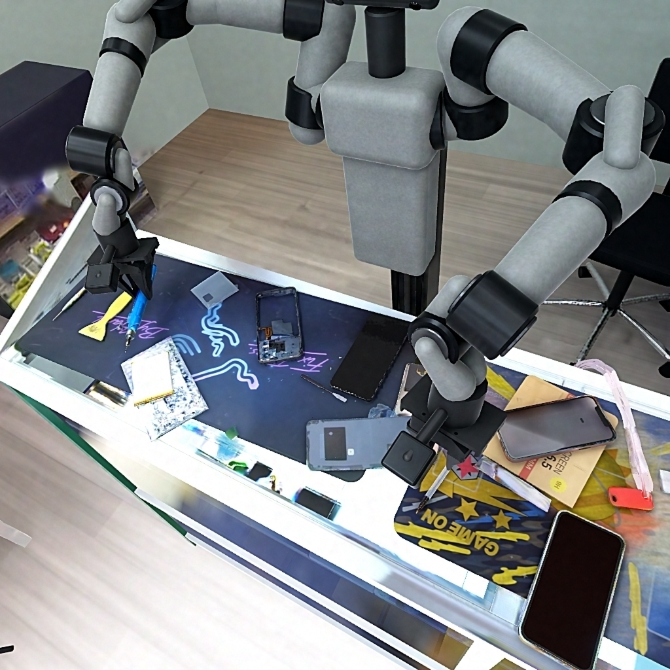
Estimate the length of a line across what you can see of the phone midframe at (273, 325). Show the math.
Real size ≈ 7.7 cm
Edges: (256, 327), (300, 323)
Size in pixels = √((300 - 256)² + (327 - 323)²) = 44 px
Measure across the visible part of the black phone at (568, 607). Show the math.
Real size ≈ 16.1 cm
Edges: (552, 659), (596, 523)
Size in pixels = √((596 - 552)² + (659 - 523)²) = 143 px
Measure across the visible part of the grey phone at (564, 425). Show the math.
Real size ≈ 15.2 cm
Edges: (498, 439), (607, 417)
Size in pixels = √((607 - 498)² + (439 - 417)²) = 111 px
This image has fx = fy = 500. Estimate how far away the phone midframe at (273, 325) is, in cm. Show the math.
Depth = focal length · real size / size in pixels = 500 · 7.7 / 44 = 87.5 cm
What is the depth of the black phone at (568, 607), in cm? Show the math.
Depth = focal length · real size / size in pixels = 500 · 16.1 / 143 = 56.3 cm
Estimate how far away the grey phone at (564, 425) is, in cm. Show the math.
Depth = focal length · real size / size in pixels = 500 · 15.2 / 111 = 68.5 cm
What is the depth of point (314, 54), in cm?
82.9
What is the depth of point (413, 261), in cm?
103.8
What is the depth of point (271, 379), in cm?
80.8
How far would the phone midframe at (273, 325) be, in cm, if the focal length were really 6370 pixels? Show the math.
Depth = focal length · real size / size in pixels = 6370 · 7.7 / 44 = 1114.8 cm
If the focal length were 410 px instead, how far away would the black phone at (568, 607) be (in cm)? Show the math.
Depth = focal length · real size / size in pixels = 410 · 16.1 / 143 = 46.2 cm
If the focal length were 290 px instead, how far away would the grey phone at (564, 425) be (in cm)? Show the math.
Depth = focal length · real size / size in pixels = 290 · 15.2 / 111 = 39.7 cm
